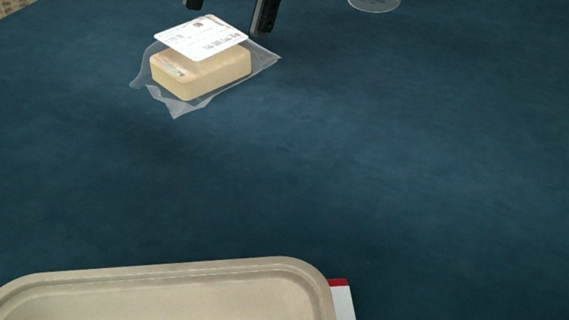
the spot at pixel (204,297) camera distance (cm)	31.9
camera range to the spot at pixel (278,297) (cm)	32.3
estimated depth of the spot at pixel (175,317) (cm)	32.2
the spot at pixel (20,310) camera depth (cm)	30.6
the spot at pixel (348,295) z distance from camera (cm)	35.3
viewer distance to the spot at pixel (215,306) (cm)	32.2
